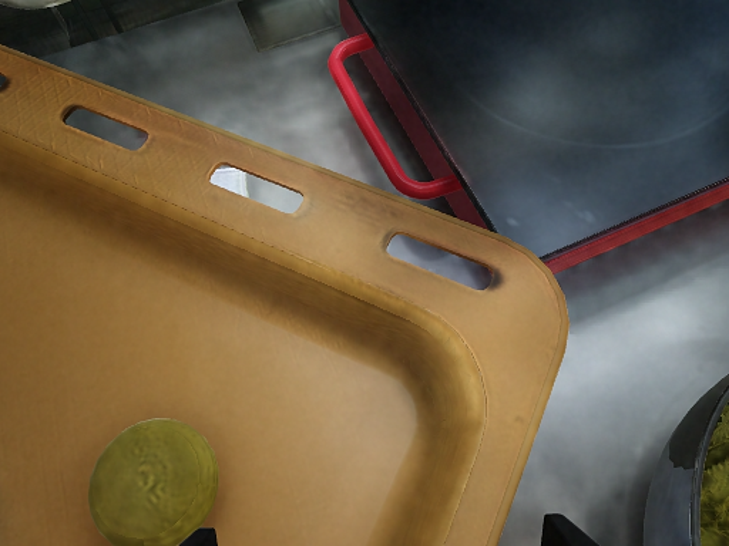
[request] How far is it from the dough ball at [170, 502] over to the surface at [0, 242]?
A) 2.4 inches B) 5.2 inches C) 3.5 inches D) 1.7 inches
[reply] B) 5.2 inches
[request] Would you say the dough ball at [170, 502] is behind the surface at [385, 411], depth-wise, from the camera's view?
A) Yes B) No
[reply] B) No
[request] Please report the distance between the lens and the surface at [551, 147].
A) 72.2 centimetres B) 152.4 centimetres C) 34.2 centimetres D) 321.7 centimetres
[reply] C) 34.2 centimetres
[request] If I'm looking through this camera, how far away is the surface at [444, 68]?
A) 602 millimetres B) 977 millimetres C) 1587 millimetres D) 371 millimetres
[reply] D) 371 millimetres
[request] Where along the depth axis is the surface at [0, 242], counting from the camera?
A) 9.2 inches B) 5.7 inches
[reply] A) 9.2 inches
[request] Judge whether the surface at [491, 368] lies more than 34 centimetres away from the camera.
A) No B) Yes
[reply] A) No
